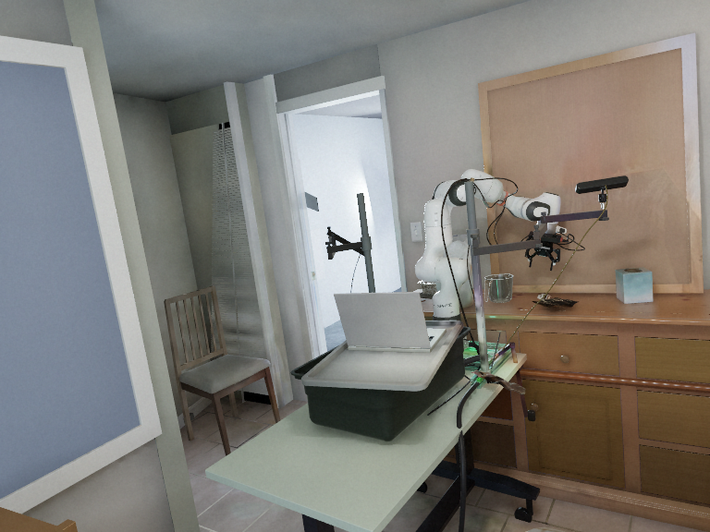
Operator: Compute the depth of the chair located at (219,379) in camera coordinates.
Robot: 3.07 m
Operator: Out of the laptop located at (374,320) and pixel (254,375), which is closer in?
Robot: The laptop located at (374,320)
Operator: Pixel (362,226) to the blue tissue box located at (632,280), how far?
Robot: 1.17 m
